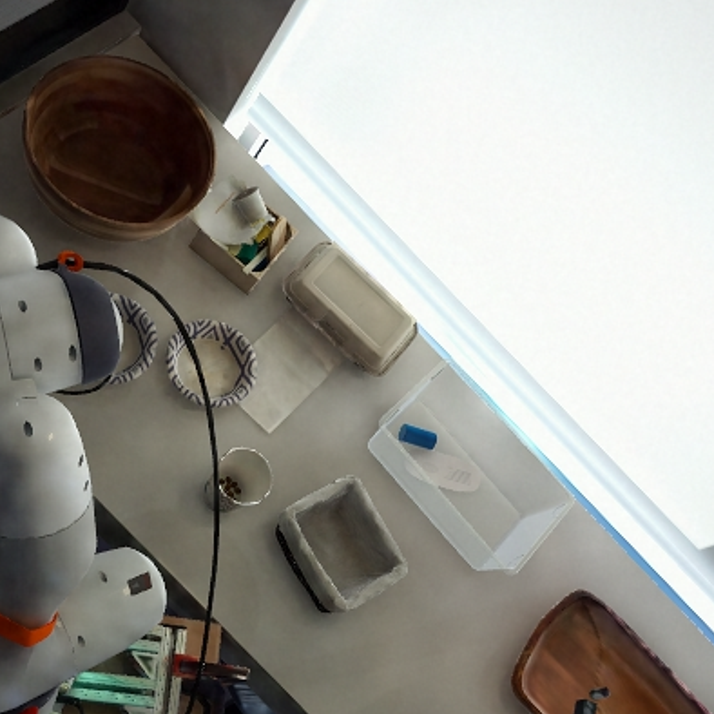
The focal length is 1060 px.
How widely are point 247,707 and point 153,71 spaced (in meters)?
1.117

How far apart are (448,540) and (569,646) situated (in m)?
0.282

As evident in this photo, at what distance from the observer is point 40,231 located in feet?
5.545

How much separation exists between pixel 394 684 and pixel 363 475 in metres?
0.343

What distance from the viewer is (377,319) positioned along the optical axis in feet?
5.964

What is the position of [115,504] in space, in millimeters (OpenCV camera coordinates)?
(-365, 223, 1580)

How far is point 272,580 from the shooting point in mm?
1642

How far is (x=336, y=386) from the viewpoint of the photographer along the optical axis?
1.819 meters

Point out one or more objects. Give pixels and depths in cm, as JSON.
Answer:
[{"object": "clear plastic bin", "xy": [481, 531], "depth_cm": 183.6}, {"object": "beige box", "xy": [203, 249], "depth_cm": 177.5}, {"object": "takeaway container", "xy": [323, 279], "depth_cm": 180.0}, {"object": "white patterned paper cup", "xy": [256, 475], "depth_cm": 161.7}, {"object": "large wooden bowl", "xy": [142, 158], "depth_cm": 179.1}, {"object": "grey basket", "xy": [354, 551], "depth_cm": 169.8}]

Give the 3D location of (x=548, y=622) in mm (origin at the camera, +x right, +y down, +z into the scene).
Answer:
(322, 447, 1767)

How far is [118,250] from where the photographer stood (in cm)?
173.6

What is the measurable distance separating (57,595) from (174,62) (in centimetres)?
118.0

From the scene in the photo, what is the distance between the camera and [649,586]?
6.403 feet

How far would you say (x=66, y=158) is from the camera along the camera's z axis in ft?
5.676

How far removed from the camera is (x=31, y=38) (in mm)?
1774

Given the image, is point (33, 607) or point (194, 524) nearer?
point (33, 607)

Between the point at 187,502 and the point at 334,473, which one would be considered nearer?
the point at 187,502
